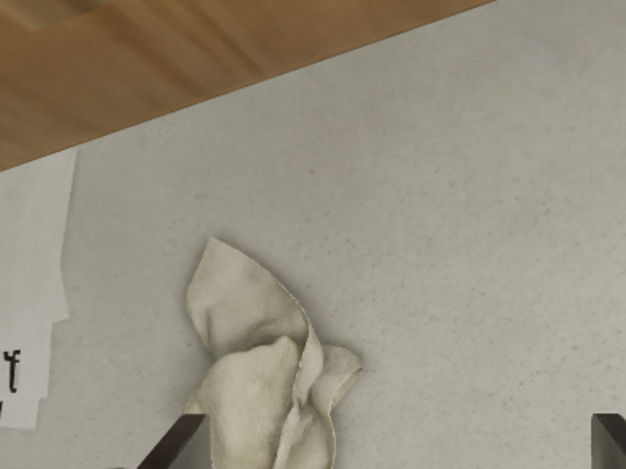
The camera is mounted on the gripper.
remaining fingertip advance to the spot at pixel (278, 26)	0.4 in
pre-approach gripper alignment for the spot at pixel (143, 64)	left by 2.6 in, up by 3.6 in
lateral and vertical fingertip move to the spot at pixel (278, 26)	left by 1.3 in, up by 4.0 in
gripper-frame in-plane gripper move to the spot at pixel (159, 106)	left by 2.7 in, up by 3.3 in
viewer distance to the spot at pixel (159, 106)	8.8 in
